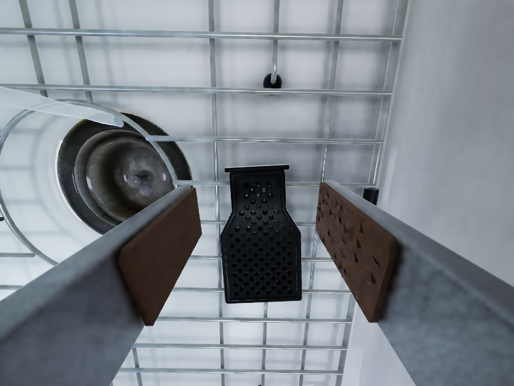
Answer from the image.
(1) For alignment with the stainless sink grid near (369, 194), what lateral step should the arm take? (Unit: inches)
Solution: 2.9 in right
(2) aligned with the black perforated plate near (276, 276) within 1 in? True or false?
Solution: false
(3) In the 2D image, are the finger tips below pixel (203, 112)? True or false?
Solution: true
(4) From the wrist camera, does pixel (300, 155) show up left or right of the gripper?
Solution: right
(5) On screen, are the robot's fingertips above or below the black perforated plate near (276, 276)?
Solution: above
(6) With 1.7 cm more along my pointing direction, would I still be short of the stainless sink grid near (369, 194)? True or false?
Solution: true
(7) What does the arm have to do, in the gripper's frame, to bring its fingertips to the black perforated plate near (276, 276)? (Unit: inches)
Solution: 0.5 in right / 2.2 in down / 0.7 in forward
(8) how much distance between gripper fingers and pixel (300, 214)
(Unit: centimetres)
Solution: 6.9 cm
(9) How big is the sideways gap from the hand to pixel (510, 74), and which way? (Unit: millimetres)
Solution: 111 mm right
